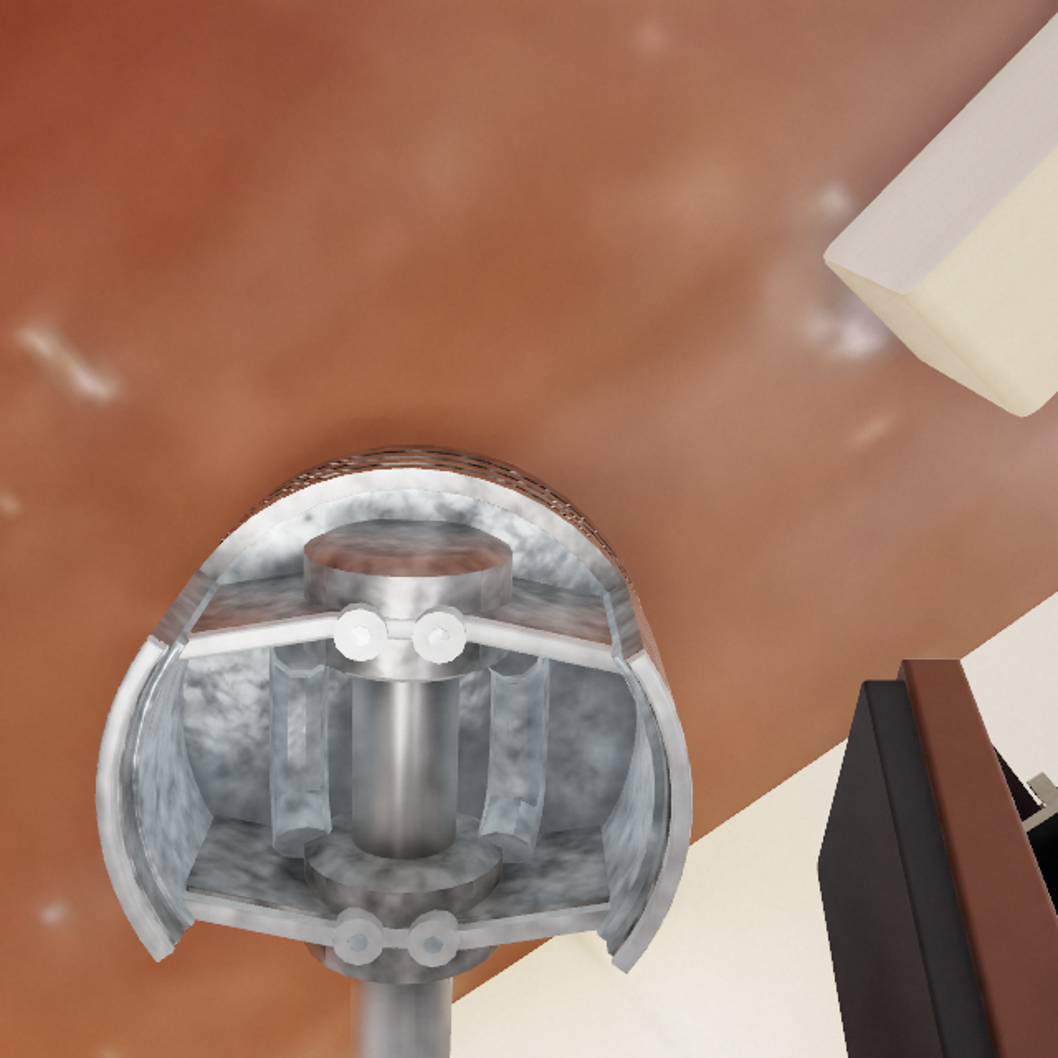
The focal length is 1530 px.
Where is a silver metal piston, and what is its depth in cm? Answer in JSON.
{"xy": [480, 690], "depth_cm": 14.8}
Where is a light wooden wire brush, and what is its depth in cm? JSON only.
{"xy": [1000, 227], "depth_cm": 12.2}
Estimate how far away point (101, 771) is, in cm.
12.7
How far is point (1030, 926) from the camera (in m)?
0.097
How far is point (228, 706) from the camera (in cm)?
14.8
